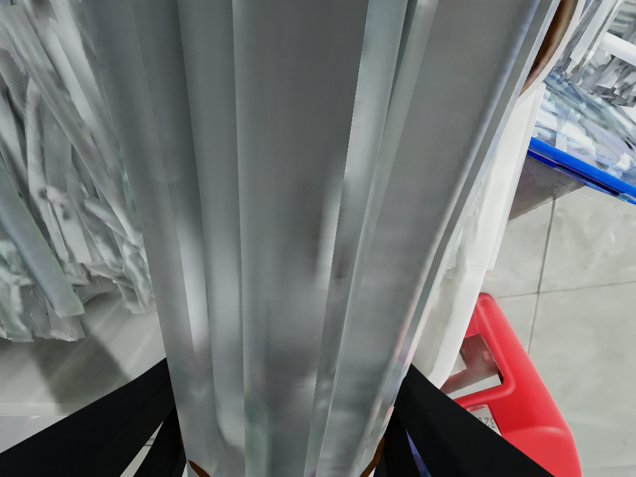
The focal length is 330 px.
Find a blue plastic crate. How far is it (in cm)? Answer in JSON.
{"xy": [565, 166], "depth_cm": 44.0}
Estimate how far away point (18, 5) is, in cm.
19.3
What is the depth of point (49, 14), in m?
0.200
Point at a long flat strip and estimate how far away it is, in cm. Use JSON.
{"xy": [31, 246], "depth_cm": 31.0}
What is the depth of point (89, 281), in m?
0.351
